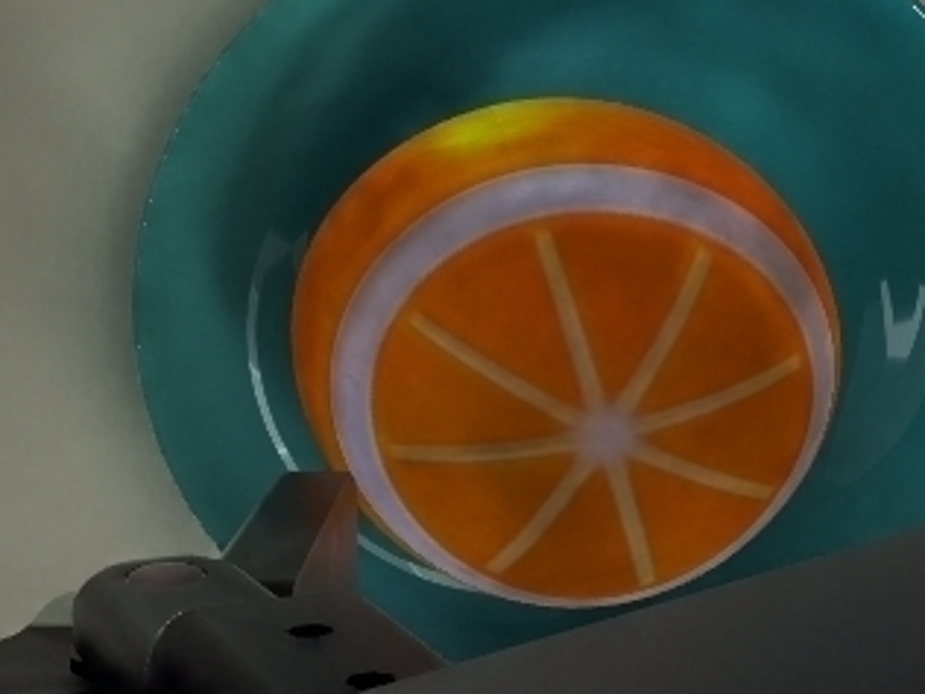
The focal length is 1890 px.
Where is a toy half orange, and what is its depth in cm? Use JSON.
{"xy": [651, 420], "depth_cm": 18.3}
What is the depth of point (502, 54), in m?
0.218
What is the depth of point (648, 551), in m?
0.190
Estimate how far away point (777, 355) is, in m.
0.187
